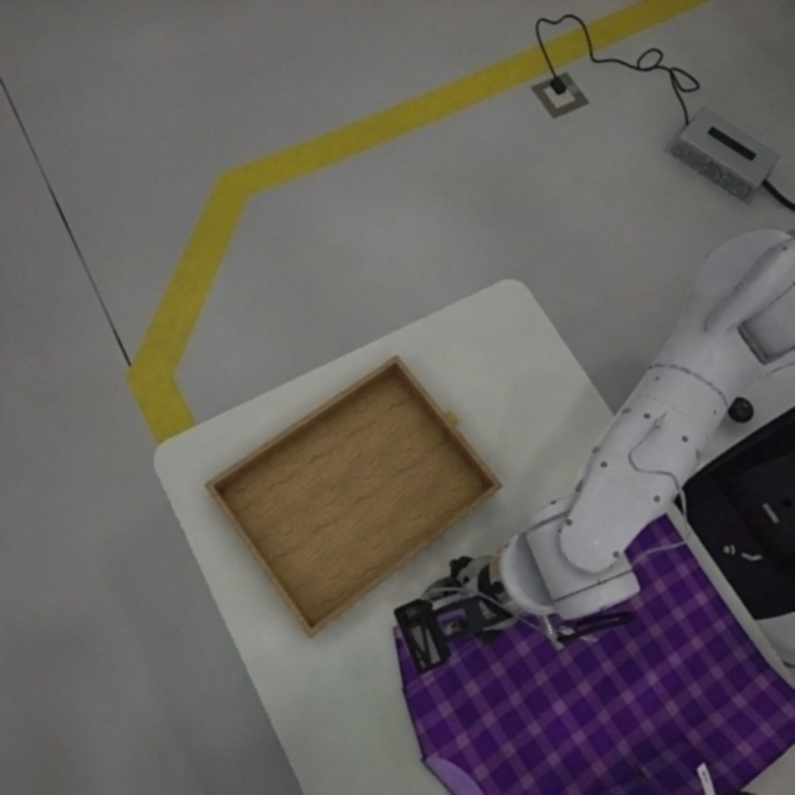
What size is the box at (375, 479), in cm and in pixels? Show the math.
Actual size ≈ 30.7 cm
Opposite edges: (257, 561), (454, 426)
Apparent size = sqrt((454 - 257)^2 + (561 - 426)^2) = 239 px
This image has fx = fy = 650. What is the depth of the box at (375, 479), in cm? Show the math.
Distance = focal length * actual size / apparent size = 650 * 30.7 / 239 = 83.5 cm
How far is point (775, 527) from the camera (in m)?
1.29
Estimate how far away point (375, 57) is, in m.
1.88
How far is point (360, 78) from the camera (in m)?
1.86
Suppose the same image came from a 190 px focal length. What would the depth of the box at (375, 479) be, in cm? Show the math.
Distance = focal length * actual size / apparent size = 190 * 30.7 / 239 = 24.4 cm
